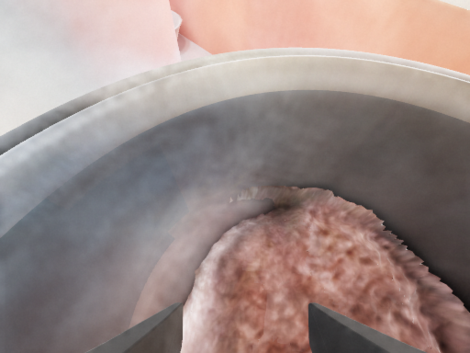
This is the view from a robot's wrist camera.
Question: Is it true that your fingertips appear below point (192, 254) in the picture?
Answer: Yes.

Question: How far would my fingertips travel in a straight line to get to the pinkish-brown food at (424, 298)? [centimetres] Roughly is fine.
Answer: Distance is 14 cm.

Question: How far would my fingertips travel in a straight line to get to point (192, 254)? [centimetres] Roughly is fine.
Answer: Distance is 10 cm.

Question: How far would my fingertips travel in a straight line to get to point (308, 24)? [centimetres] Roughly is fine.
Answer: Distance is 36 cm.

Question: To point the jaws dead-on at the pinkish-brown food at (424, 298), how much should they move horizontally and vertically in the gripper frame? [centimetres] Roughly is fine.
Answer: Move 12 cm to the right and 3 cm down.

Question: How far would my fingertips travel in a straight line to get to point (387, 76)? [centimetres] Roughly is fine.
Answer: Distance is 11 cm.

